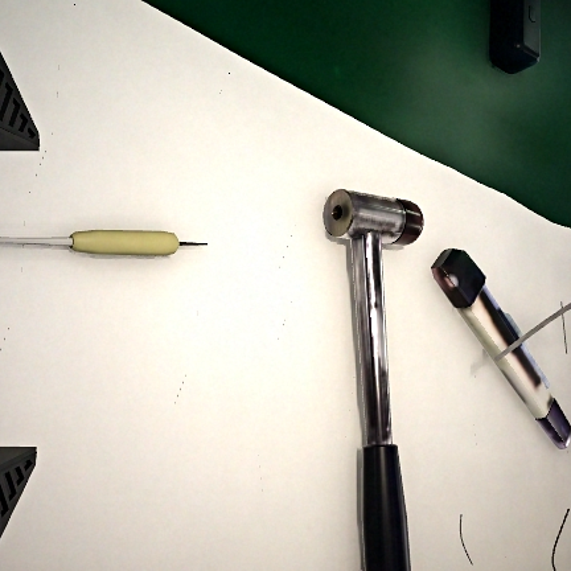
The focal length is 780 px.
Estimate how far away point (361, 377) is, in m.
0.445
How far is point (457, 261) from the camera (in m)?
0.508
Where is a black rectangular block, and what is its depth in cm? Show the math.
Position in the image: (512, 46)
Edges: (489, 37), (540, 37)
Size in pixels = 540 − 489 = 51 px
Real size ≈ 3.9 cm
Depth = focal length × real size ÷ size in pixels = 780 × 3.9 ÷ 51 = 59.6 cm
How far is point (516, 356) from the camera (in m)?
0.530
